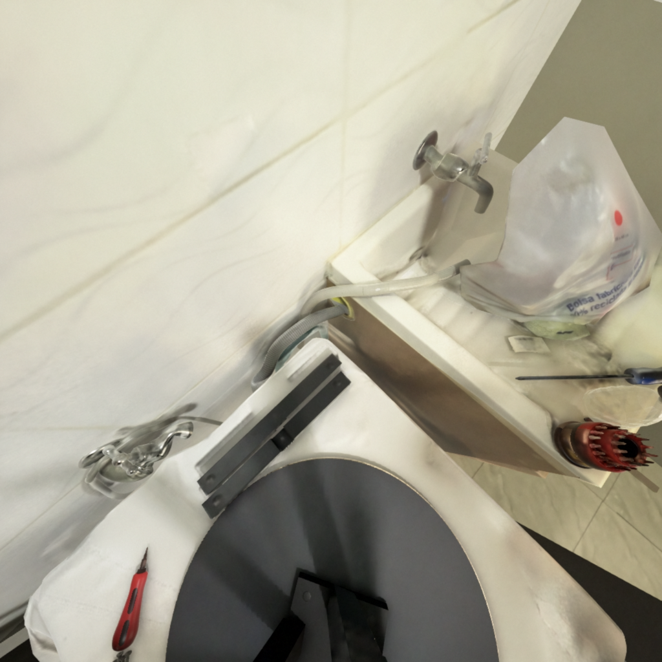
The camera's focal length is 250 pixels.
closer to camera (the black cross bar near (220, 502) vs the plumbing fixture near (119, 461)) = The plumbing fixture.
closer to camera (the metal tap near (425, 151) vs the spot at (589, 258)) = The spot at (589, 258).
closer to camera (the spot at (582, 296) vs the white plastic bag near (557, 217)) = The white plastic bag near (557, 217).
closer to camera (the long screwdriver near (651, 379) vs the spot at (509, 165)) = The long screwdriver near (651, 379).
